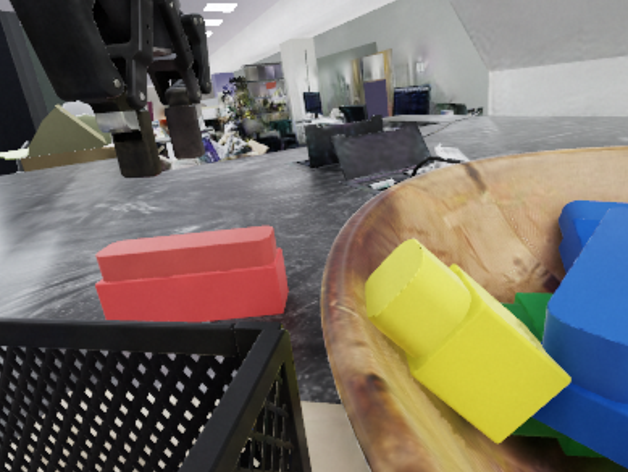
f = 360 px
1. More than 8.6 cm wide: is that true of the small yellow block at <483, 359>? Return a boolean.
False
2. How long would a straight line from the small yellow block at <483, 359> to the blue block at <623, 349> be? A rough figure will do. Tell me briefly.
Straight line: 4 cm.
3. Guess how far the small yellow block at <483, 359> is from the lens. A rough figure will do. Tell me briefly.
About 11 cm from the camera.
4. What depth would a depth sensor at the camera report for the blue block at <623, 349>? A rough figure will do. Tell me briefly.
Approximately 10 cm.
